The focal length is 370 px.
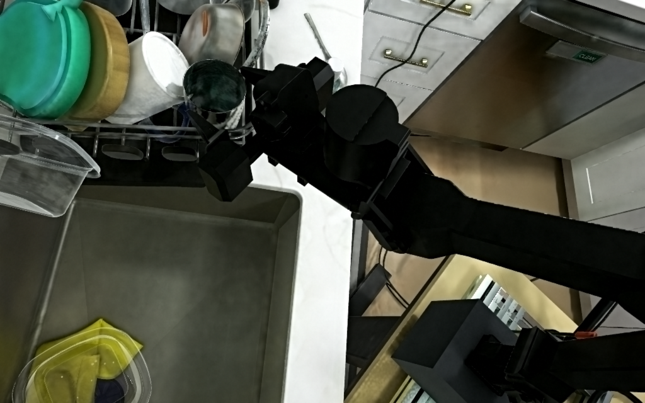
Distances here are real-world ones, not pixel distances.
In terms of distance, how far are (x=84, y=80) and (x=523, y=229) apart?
443 mm

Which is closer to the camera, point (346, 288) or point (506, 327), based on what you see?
point (346, 288)

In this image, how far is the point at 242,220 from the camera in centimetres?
76.6

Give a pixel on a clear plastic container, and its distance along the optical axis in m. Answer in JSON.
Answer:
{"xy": [33, 178], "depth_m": 0.357}

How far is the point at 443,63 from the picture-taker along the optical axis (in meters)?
1.245

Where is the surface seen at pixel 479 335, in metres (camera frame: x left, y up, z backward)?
(-0.251, -0.214, -0.592)

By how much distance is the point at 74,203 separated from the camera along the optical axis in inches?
27.65

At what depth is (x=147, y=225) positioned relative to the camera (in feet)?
2.384

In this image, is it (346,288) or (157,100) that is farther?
(346,288)

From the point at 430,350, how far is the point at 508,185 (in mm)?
1519

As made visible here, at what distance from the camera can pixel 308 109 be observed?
349mm

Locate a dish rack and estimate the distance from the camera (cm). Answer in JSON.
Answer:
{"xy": [109, 148], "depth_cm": 38.8}

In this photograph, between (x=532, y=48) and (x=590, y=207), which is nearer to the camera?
(x=532, y=48)

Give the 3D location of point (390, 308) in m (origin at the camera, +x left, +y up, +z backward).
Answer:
(-0.281, -0.446, -1.540)

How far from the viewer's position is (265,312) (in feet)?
2.410

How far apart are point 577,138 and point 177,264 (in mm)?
1744

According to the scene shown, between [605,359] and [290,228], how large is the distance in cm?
46.0

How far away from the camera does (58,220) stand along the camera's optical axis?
2.183ft

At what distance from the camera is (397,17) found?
107.7 centimetres
